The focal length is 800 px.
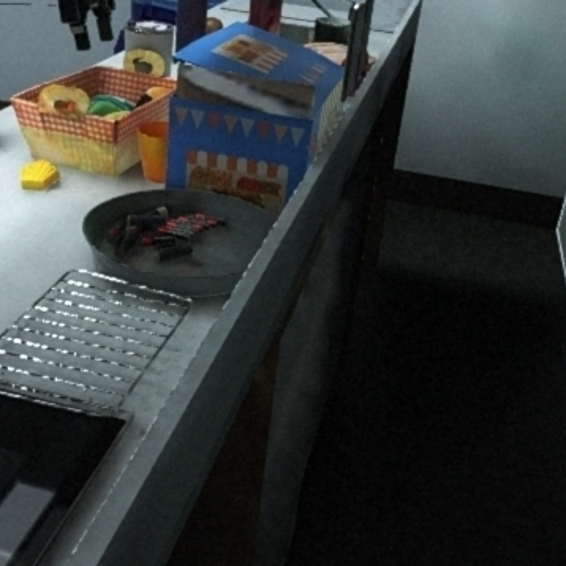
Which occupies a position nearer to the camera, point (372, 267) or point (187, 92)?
point (187, 92)

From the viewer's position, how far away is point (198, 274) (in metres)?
0.95

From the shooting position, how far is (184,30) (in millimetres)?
1839

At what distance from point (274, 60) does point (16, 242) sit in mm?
440

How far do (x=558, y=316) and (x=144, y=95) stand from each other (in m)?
1.90

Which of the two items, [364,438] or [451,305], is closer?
[364,438]

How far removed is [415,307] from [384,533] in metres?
1.02

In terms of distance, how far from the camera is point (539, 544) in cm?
183.8

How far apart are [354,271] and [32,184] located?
1077mm

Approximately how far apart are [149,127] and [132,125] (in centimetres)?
3.2

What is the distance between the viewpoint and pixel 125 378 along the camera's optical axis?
0.76 m

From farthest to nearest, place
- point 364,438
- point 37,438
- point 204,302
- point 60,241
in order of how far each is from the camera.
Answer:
point 364,438 → point 60,241 → point 204,302 → point 37,438

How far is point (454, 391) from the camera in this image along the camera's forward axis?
2.31 metres

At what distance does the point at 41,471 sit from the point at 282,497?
2.293 feet

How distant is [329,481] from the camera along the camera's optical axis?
1.93m

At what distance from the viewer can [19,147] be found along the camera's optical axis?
1252mm

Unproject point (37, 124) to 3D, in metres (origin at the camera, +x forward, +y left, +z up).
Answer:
(1.160, 0.365, 0.235)

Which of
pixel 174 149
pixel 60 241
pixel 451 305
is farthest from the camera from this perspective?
pixel 451 305

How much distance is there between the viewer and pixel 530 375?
241.9 cm

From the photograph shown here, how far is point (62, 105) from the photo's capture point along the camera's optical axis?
127.1 centimetres

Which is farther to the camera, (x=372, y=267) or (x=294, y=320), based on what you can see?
(x=372, y=267)

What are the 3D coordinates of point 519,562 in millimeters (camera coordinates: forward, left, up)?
(1787, -506, -596)

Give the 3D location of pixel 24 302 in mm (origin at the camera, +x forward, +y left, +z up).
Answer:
(858, 279, -21)
